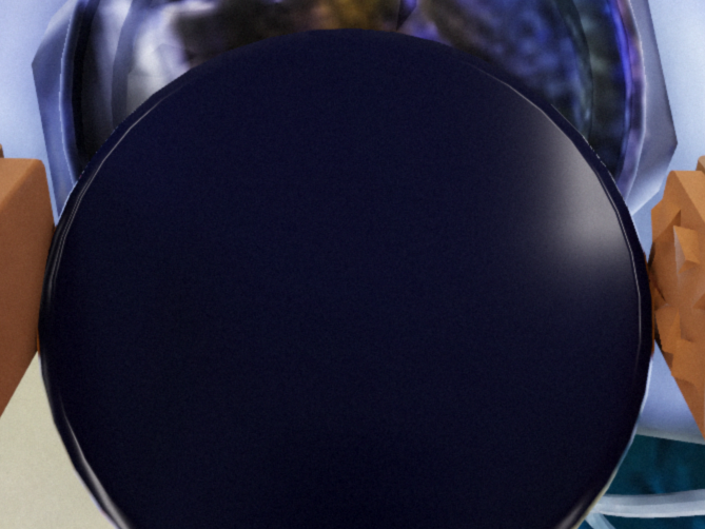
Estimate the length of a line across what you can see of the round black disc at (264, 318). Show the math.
Actual span ≈ 4.3 cm
Edge pixels: (41, 292), (652, 364)
Apparent span = √((652 − 41)² + (364 − 292)²) = 615 px
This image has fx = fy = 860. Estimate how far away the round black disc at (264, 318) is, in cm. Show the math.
Depth = focal length × actual span / apparent span = 860 × 4.3 / 615 = 6.0 cm
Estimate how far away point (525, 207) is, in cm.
6.4
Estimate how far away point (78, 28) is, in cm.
7.0
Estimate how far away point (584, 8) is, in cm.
7.2
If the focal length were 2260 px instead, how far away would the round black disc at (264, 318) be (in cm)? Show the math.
Depth = focal length × actual span / apparent span = 2260 × 4.3 / 615 = 15.8 cm
